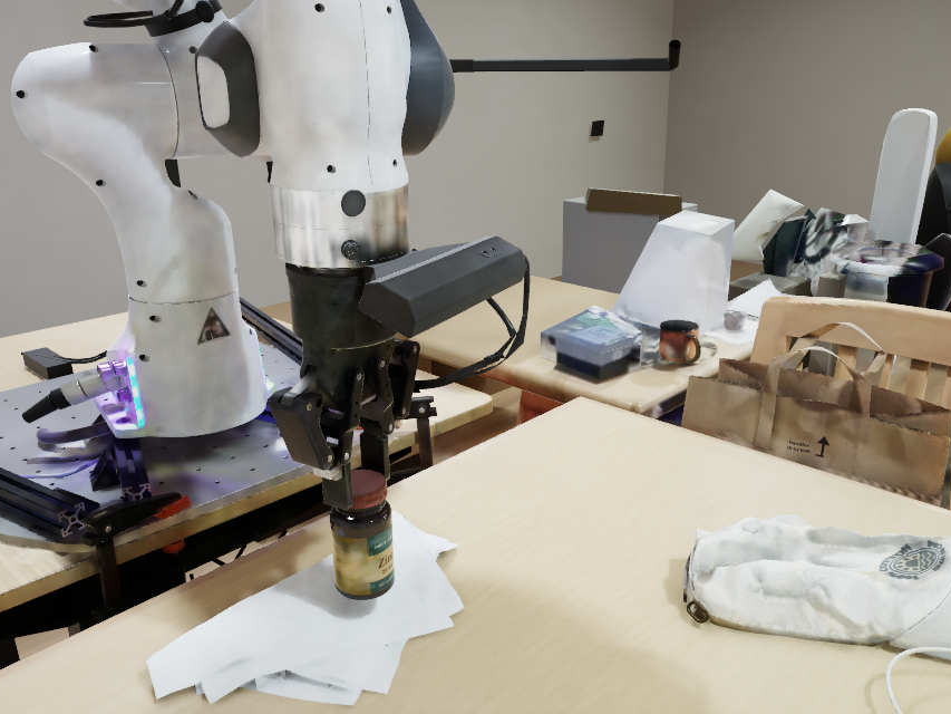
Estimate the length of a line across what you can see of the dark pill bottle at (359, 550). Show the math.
Physical span: about 4.5 cm
Edge pixels: (332, 552), (393, 548)
Apparent span = sqrt((393 - 332)^2 + (552 - 548)^2) = 61 px
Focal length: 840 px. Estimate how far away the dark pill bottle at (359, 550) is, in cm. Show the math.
Depth = focal length * physical span / apparent span = 840 * 4.5 / 61 = 62.0 cm
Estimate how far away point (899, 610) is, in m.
0.630
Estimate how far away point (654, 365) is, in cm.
213.6
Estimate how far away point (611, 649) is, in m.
0.633
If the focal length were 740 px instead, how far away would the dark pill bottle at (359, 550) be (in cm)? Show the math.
Depth = focal length * physical span / apparent span = 740 * 4.5 / 61 = 54.6 cm
